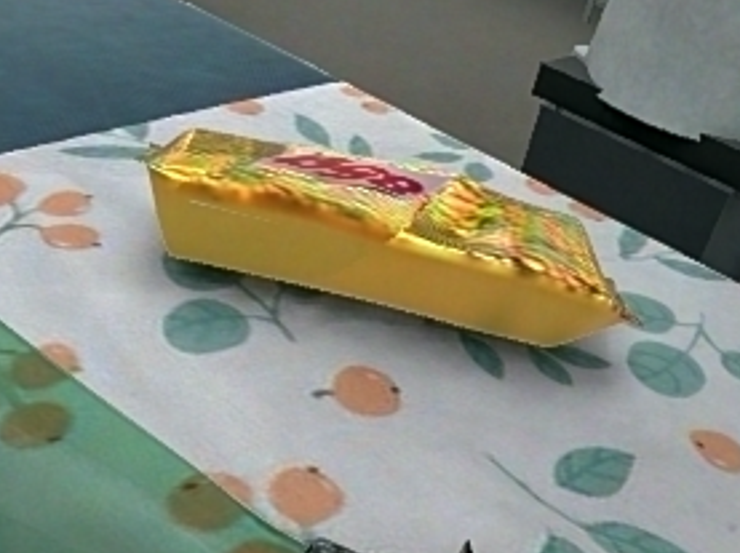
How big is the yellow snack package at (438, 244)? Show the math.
True size: about 16.9 cm
Endpoints: (149, 174), (616, 288)
Apparent size = sqrt((616 - 149)^2 + (288 - 174)^2) = 481 px
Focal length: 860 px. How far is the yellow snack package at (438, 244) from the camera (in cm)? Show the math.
Distance from the camera = focal length * true size / apparent size = 860 * 16.9 / 481 = 30.2 cm
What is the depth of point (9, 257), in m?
0.323
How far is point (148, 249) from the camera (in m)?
0.346
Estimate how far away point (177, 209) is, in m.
0.311
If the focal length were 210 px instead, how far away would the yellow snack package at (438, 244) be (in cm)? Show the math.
Distance from the camera = focal length * true size / apparent size = 210 * 16.9 / 481 = 7.4 cm
